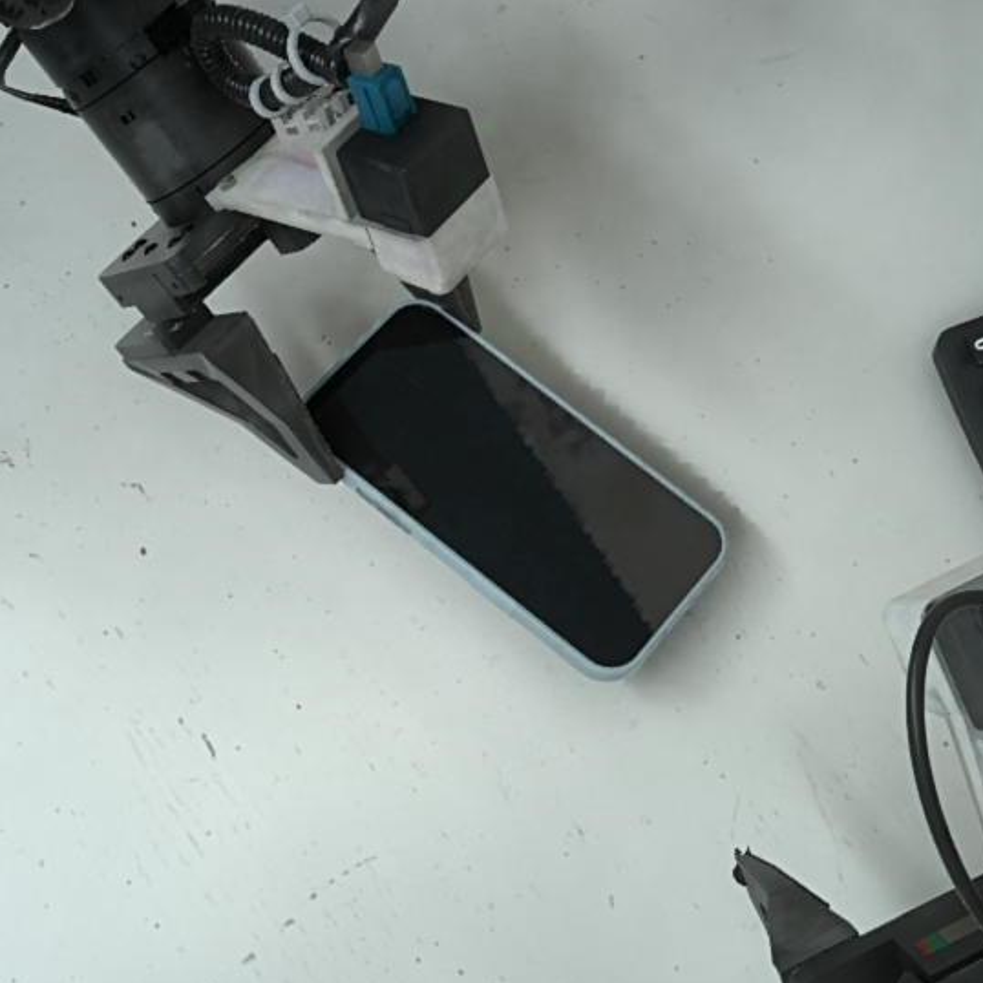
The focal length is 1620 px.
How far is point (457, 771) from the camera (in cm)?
56.8
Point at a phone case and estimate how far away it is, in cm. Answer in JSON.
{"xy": [554, 640], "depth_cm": 54.1}
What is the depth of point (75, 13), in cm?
48.3
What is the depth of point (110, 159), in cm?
68.5
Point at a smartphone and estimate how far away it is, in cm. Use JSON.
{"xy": [589, 538], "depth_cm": 55.7}
